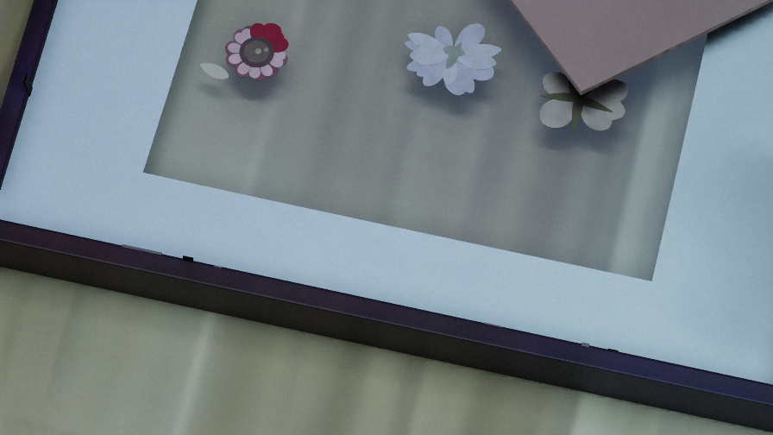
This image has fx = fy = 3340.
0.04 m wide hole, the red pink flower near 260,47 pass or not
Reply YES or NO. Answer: YES
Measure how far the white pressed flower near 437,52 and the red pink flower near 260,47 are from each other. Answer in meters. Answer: 0.07
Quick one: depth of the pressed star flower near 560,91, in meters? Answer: 1.27
